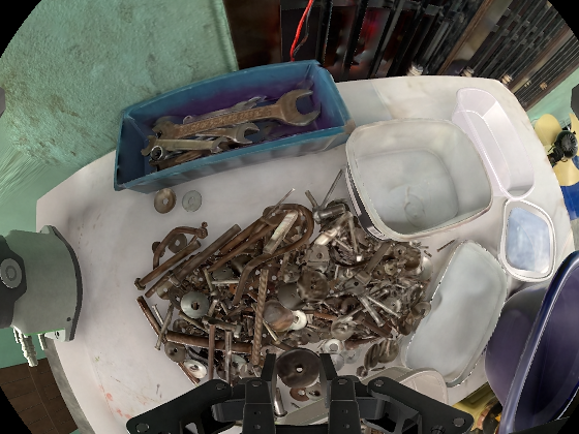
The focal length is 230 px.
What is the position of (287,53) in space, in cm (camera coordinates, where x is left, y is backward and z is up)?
(0.4, -31.3, 26.6)

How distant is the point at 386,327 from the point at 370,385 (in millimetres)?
183

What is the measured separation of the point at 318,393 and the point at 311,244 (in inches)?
7.16

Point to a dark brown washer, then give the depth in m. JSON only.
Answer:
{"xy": [311, 360], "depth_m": 0.135}

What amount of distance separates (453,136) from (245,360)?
387 mm

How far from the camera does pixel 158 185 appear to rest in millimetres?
256

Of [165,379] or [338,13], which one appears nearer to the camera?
[165,379]

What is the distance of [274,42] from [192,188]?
0.704 ft

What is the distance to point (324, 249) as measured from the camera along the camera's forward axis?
0.837 ft

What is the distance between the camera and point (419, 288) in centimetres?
25.4

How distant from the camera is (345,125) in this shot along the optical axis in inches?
9.02

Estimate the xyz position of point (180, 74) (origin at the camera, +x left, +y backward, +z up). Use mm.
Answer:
(138, -234, 180)

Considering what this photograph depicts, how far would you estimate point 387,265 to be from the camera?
25.2 centimetres

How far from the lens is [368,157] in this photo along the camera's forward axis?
0.287m

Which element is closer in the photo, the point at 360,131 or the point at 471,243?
the point at 360,131

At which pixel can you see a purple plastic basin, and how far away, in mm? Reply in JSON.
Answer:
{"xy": [518, 353], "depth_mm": 142}

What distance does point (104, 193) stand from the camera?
275 millimetres

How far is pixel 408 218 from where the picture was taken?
0.266m
